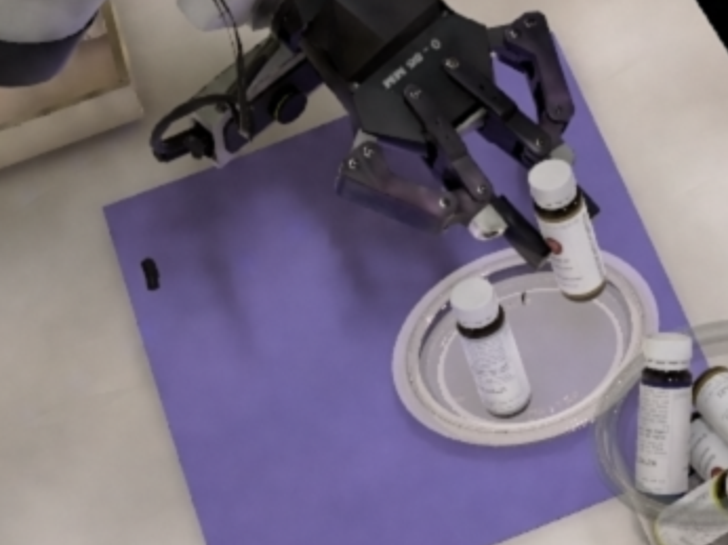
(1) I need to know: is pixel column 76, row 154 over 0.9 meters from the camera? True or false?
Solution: True
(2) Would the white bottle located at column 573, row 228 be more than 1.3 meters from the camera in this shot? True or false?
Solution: True
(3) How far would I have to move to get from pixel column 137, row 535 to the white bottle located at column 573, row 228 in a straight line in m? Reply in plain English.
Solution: The segment joining pixel column 137, row 535 and the white bottle located at column 573, row 228 has a length of 0.26 meters.
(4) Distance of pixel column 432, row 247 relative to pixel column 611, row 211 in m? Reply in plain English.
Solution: The real-world distance between pixel column 611, row 211 and pixel column 432, row 247 is approximately 0.09 meters.
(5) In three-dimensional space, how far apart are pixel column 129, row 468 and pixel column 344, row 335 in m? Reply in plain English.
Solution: The distance separating pixel column 129, row 468 and pixel column 344, row 335 is roughly 0.13 meters.
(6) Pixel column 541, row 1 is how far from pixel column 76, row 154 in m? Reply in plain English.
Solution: The distance of pixel column 76, row 154 from pixel column 541, row 1 is about 0.27 meters.
